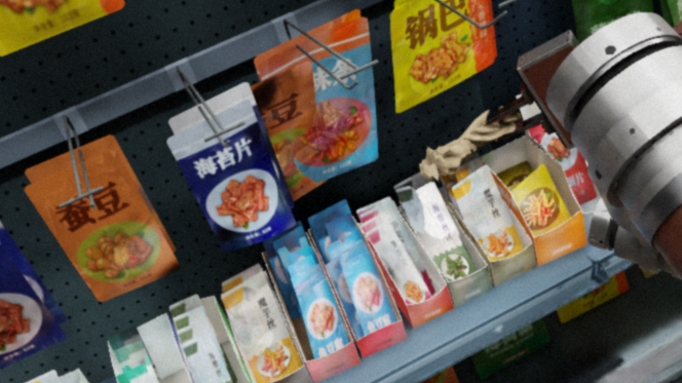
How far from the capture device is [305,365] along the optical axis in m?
1.140

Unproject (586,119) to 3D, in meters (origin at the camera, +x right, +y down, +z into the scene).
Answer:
(0.157, -0.046, 0.489)

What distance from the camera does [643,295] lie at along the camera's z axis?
1517mm

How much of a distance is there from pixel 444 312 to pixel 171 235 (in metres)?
0.433

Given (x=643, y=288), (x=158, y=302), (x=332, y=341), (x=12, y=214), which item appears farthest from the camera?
(x=643, y=288)

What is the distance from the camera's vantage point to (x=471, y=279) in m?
1.143

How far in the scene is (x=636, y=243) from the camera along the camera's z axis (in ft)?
2.717

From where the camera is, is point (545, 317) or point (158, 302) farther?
point (545, 317)

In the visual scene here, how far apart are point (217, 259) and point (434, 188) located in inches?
14.39

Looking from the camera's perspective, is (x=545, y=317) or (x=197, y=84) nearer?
(x=197, y=84)

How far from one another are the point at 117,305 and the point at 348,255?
1.212ft

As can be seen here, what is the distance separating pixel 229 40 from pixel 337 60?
0.503 feet

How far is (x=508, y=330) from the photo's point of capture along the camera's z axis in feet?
3.717

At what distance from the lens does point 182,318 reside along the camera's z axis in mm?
1139

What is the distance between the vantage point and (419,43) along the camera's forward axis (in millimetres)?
1111

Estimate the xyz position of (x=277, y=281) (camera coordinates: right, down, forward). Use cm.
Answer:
(-10.1, 14.5, 122.6)

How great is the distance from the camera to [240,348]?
3.706ft
